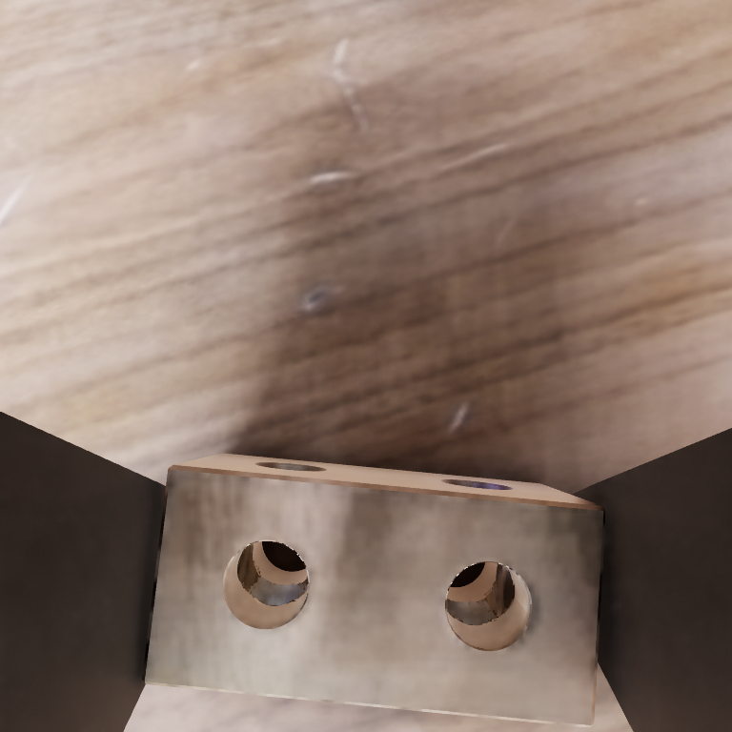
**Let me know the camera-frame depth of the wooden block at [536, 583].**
8.1 centimetres from the camera.

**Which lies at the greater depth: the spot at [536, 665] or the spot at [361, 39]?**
The spot at [361, 39], it's more distant.

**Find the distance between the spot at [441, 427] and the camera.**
Depth: 11.3 centimetres.

